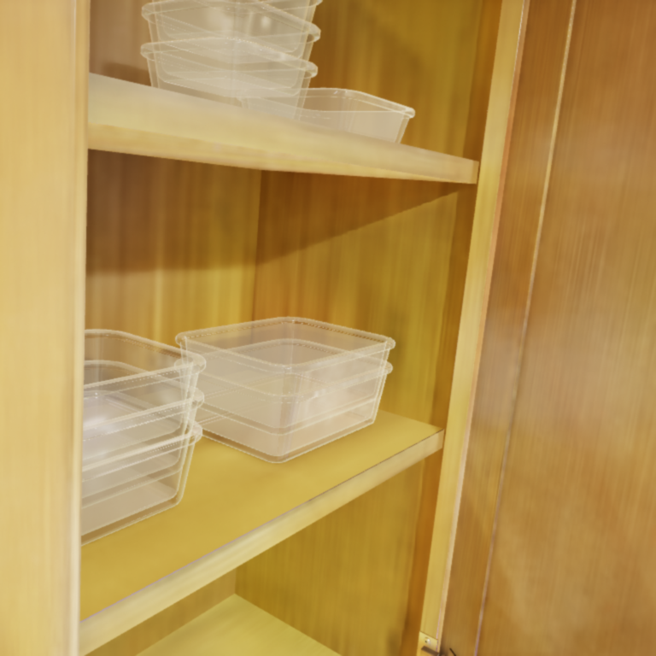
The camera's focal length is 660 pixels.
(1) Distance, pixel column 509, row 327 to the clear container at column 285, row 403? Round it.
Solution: 20 cm
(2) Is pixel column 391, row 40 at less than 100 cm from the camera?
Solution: yes
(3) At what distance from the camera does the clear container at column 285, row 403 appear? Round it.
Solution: 51 cm
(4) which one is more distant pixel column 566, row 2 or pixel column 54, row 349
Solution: pixel column 566, row 2
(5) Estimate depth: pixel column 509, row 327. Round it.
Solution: 55 cm
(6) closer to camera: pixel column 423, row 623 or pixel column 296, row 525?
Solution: pixel column 296, row 525
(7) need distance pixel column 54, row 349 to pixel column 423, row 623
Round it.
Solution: 56 cm
